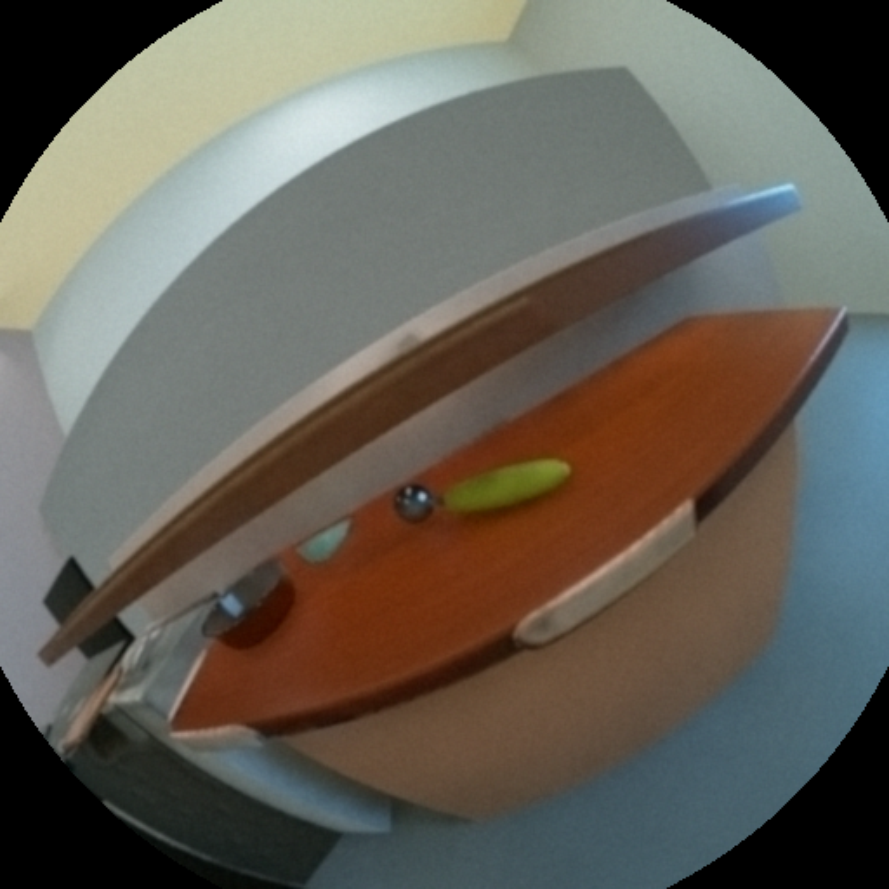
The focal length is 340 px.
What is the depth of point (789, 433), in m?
0.234
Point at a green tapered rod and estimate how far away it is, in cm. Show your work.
Position in the image: (518, 488)
Endpoints: (479, 475), (485, 508)
Size in the image = sqrt((485 - 479)^2 + (508 - 475)^2) = 34 px
Physical size: about 2.6 cm
Distance from the camera = focal length * physical size / size in the image = 340 * 2.6 / 34 = 26.0 cm
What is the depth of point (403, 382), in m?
0.163
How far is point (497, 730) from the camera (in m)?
0.261
